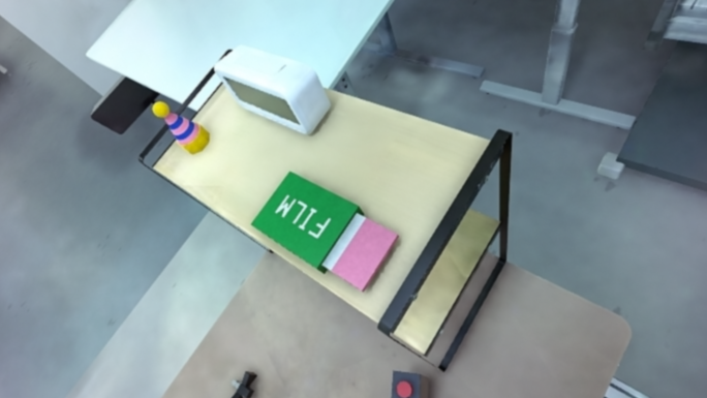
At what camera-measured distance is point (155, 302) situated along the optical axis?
1903mm

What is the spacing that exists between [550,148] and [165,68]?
1.520 metres

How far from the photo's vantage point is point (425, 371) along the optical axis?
0.604 m

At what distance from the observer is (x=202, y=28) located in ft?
4.378

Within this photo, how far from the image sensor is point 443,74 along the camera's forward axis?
198.4 cm

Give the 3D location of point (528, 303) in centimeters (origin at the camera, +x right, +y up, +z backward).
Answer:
(27.1, -16.2, -60.4)

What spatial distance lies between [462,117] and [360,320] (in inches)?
55.08

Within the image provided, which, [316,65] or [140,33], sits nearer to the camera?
[316,65]

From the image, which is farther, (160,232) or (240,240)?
(160,232)

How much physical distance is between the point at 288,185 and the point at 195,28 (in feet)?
4.045

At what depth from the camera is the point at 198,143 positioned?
0.480 m

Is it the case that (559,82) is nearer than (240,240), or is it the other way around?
(559,82)

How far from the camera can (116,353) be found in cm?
183.8

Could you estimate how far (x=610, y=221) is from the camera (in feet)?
4.680

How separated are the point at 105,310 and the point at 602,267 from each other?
2.301 meters

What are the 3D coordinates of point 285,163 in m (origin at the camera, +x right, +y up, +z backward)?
(-0.078, 0.040, -0.432)

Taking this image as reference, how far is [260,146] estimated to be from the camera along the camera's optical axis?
45.8 centimetres
